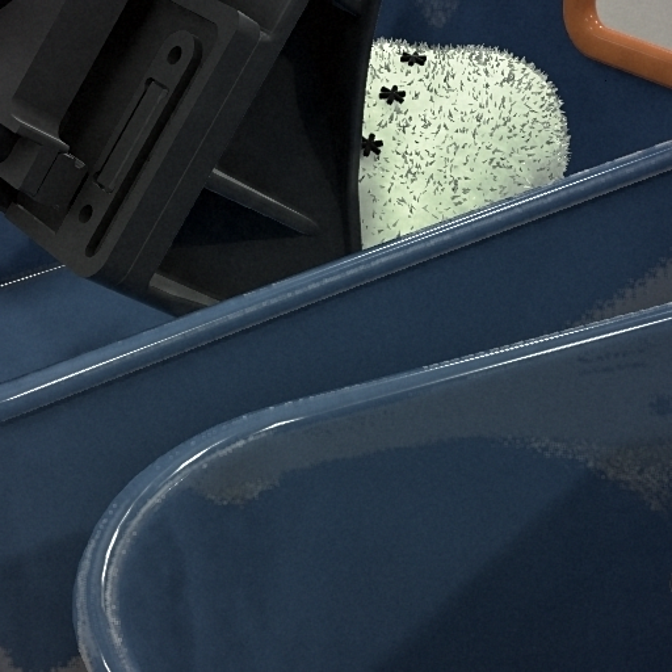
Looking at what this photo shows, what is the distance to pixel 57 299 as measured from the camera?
41.7 cm

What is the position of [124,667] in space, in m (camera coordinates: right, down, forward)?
(-0.020, 0.032, 0.157)

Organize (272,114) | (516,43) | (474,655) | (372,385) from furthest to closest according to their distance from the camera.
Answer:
(516,43), (272,114), (474,655), (372,385)

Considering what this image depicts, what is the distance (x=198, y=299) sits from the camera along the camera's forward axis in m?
0.290

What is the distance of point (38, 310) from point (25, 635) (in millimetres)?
196

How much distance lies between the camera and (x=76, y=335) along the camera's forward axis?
1.315 feet

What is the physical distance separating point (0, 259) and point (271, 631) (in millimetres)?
235

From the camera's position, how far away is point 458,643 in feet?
0.732

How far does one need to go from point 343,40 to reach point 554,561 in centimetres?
10.9

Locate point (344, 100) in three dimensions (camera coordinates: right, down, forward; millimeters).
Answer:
(2, -43, 296)

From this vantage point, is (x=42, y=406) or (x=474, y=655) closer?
(x=42, y=406)

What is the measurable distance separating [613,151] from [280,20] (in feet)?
0.642

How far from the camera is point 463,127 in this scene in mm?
354

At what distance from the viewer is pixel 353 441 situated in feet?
0.660

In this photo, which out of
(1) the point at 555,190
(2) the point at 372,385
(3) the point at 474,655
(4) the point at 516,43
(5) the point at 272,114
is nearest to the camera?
(2) the point at 372,385

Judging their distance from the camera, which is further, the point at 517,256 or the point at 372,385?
the point at 517,256

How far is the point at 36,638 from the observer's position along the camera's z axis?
22.7 centimetres

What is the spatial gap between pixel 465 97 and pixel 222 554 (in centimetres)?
18.8

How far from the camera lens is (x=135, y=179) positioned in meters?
0.268

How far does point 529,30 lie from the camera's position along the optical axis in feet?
1.492

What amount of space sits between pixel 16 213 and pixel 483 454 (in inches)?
4.33

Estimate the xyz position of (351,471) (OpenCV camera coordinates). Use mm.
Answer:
(2, 17, 203)
